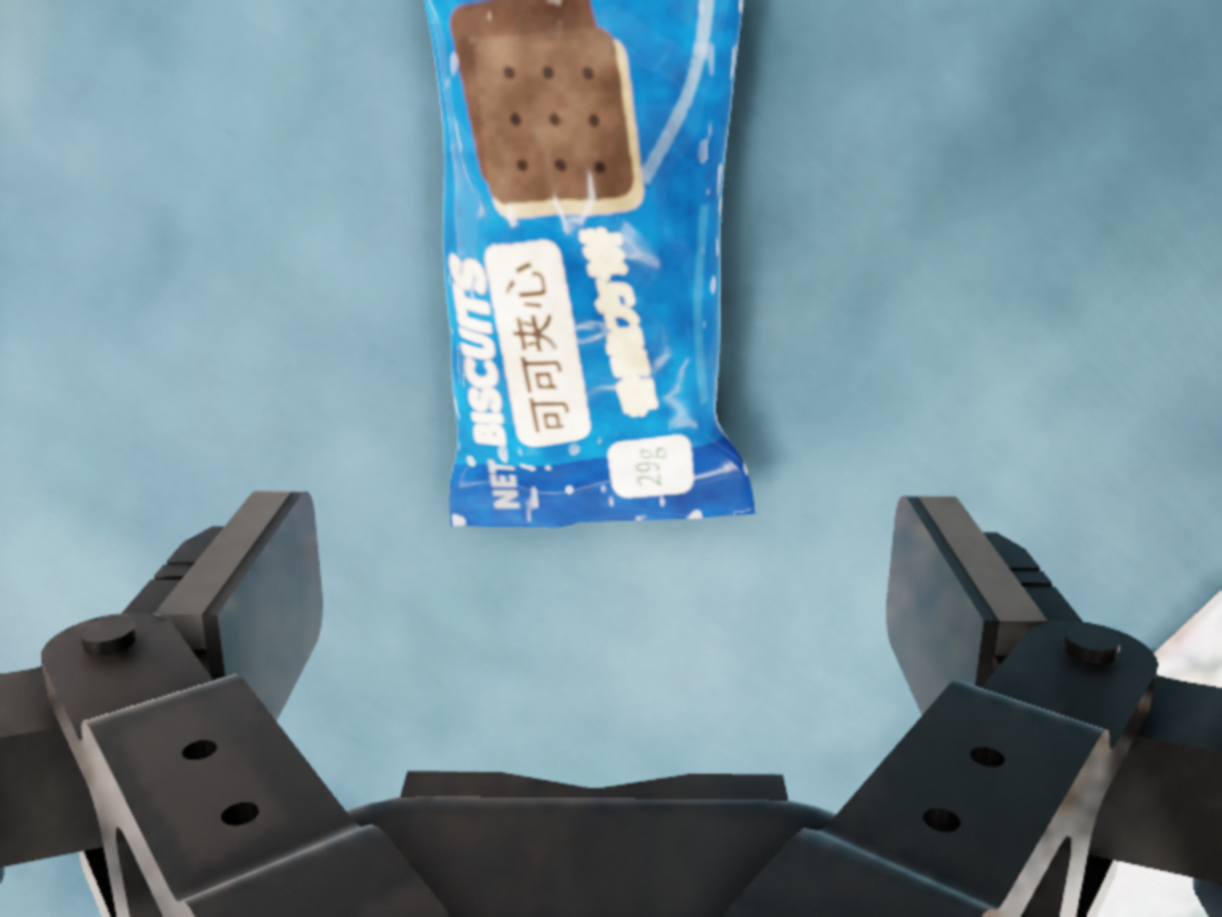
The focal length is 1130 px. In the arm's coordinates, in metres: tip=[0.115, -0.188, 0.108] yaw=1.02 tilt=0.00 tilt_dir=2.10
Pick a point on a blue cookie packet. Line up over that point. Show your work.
Blue cookie packet: at (546, 358)
Where the gripper would land: (608, 415)
Gap right in the image ≈ -0.012 m
Gap up in the image ≈ 0.012 m
Image right, in the arm's axes = (cos(yaw), sin(yaw)) = (cos(1.02), sin(1.02)) = (0.523, 0.852)
Image up, in the arm's axes = (-sin(yaw), cos(yaw)) = (-0.852, 0.523)
Move = gap right × image right + gap up × image up = -0.012 × (0.523, 0.852) + 0.012 × (-0.852, 0.523) = (-0.017, -0.004) m
New position = tip + move = (0.115, -0.188) + (-0.017, -0.004) = (0.098, -0.192) m
Distance to move = √((-0.017)² + (-0.004)²) = 0.017 m
Lined up to begin with (within 0.02 m)? 0.017 < 0.02, so yes
